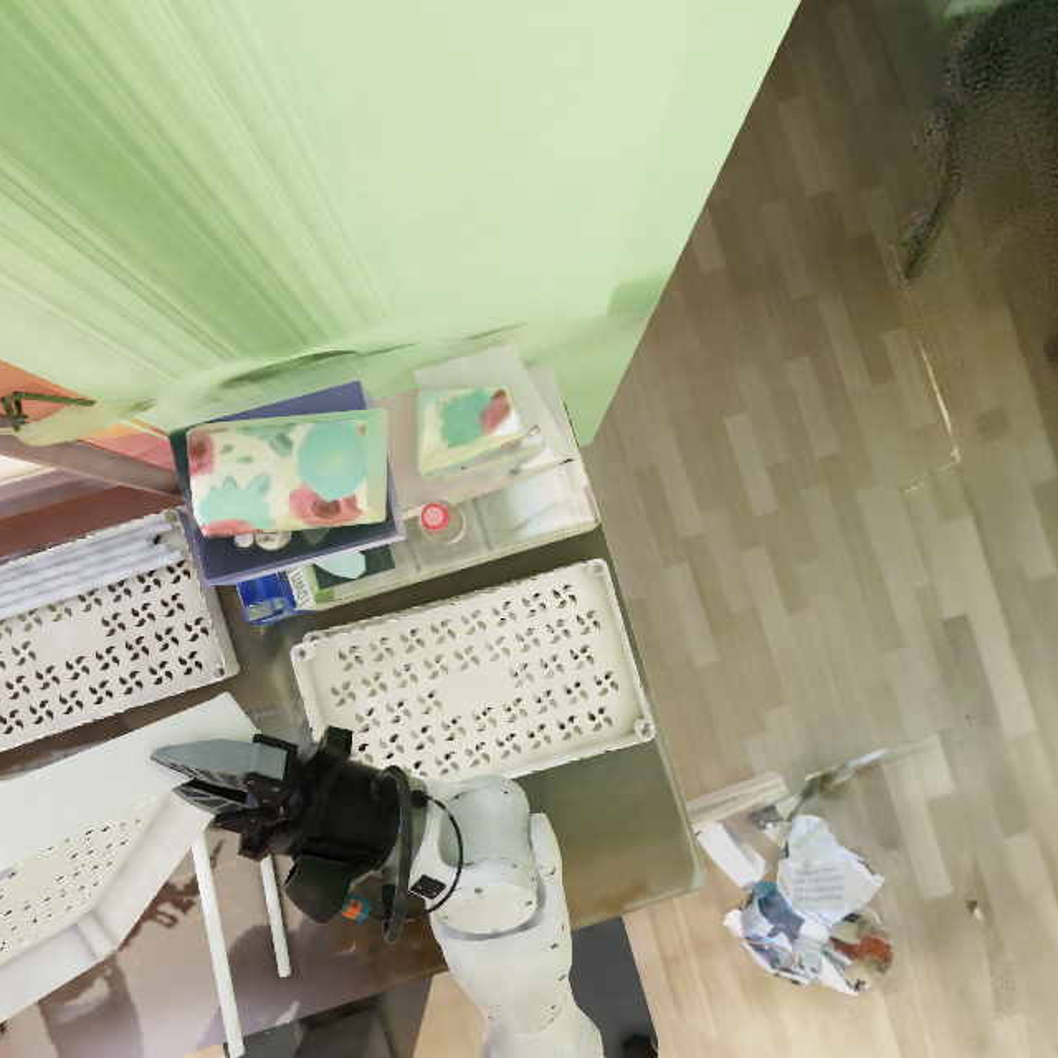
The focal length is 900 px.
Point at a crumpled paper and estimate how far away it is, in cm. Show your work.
Location: (807, 873)
Endpoints: (834, 839), (834, 988)
Size in the image = 988 - 839 = 149 px
Actual size ≈ 29.7 cm
Depth = focal length × actual size / size in the image = 900 × 29.7 / 149 = 179.4 cm
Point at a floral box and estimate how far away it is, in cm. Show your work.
Location: (265, 476)
Endpoints: (190, 482), (386, 464)
Size in the image = √((386 - 190)² + (482 - 464)²) = 197 px
Actual size ≈ 15.9 cm
Depth = focal length × actual size / size in the image = 900 × 15.9 / 197 = 72.6 cm
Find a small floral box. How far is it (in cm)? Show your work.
Location: (465, 424)
Endpoints: (416, 436), (522, 426)
Size in the image = √((522 - 416)² + (436 - 426)²) = 106 px
Actual size ≈ 9.4 cm
Depth = focal length × actual size / size in the image = 900 × 9.4 / 106 = 79.8 cm
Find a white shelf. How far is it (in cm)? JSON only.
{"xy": [104, 771], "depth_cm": 57.4}
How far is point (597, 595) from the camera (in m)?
1.01
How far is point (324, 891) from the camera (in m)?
0.59
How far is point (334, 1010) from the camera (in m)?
1.14
